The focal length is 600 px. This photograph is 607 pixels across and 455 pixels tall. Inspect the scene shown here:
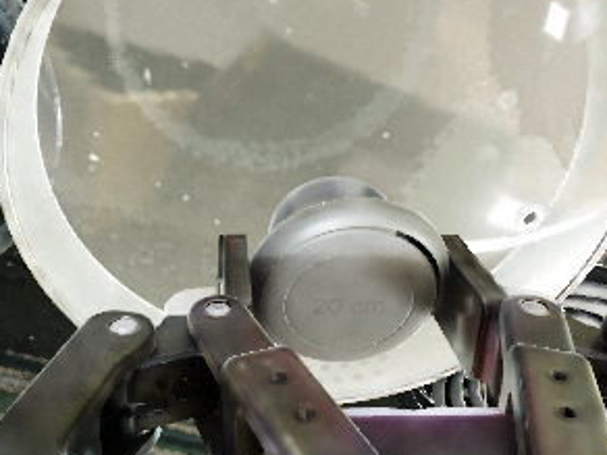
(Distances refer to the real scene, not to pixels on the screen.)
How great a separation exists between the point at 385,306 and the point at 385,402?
303 mm

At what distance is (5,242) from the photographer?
0.320 metres

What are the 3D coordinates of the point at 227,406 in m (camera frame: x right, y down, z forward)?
(-0.013, 0.030, 0.101)

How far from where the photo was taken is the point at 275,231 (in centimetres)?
14.6

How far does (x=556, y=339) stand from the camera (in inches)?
4.60

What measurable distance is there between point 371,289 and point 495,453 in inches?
2.45

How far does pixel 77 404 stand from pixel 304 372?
35 mm

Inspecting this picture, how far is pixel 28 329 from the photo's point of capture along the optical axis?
0.361 metres

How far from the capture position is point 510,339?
0.383ft

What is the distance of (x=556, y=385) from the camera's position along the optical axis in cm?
9.8

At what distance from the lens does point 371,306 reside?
0.504 feet

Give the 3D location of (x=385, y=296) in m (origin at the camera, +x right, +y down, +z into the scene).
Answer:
(0.020, 0.017, 0.152)

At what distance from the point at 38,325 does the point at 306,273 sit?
273mm

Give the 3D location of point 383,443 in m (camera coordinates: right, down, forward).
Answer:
(0.012, 0.032, 0.092)

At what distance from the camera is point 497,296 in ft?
0.448

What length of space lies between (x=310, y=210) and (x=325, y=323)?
3.1 centimetres

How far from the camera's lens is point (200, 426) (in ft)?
0.400
